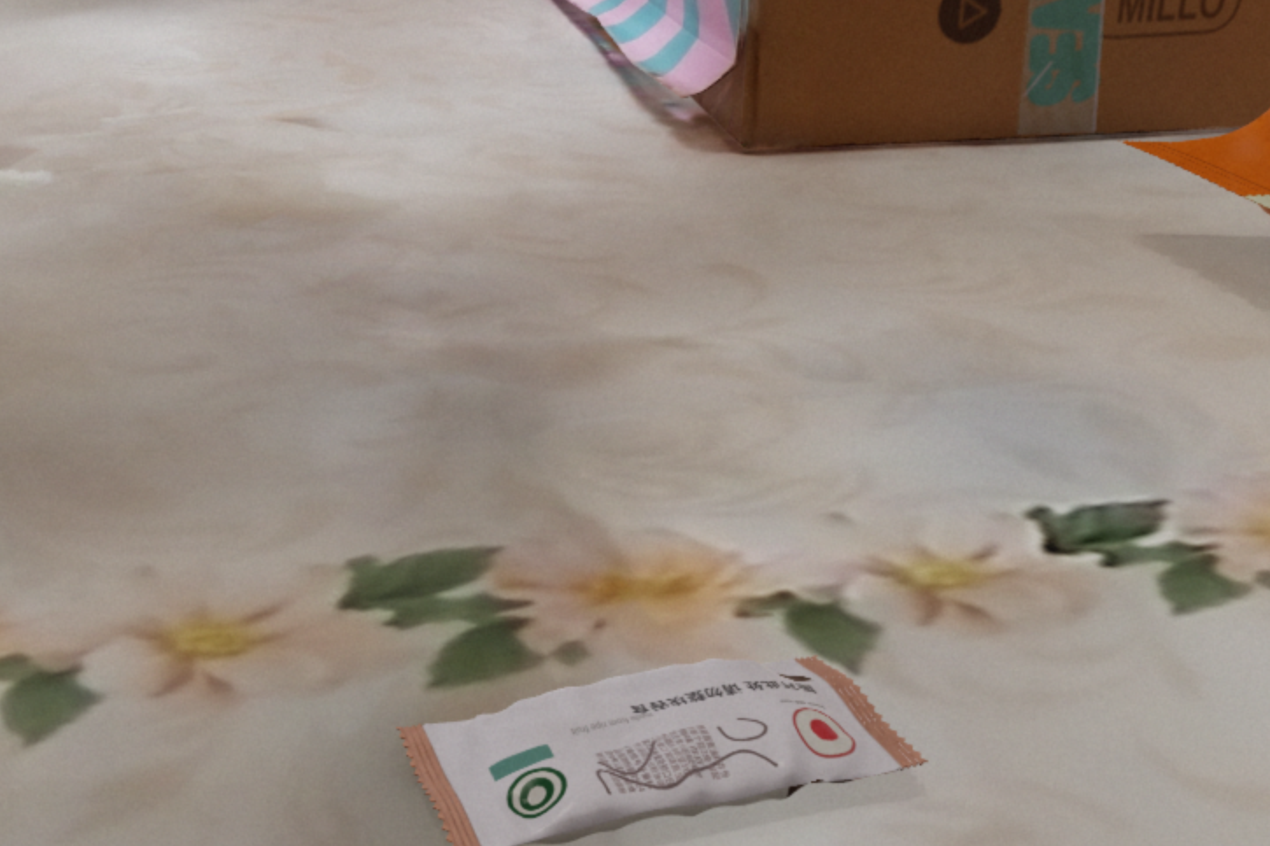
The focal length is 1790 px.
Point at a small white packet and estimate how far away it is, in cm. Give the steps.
Location: (703, 719)
Edges: (426, 793), (870, 703)
Span in pixels = sqrt((870 - 426)^2 + (793 - 703)^2) = 453 px
Actual span ≈ 5.5 cm
Distance from the camera = focal length * actual span / span in pixels = 1790 * 5.5 / 453 = 21.7 cm
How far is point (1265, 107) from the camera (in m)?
0.463
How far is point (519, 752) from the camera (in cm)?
20.3
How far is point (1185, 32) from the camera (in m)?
0.449
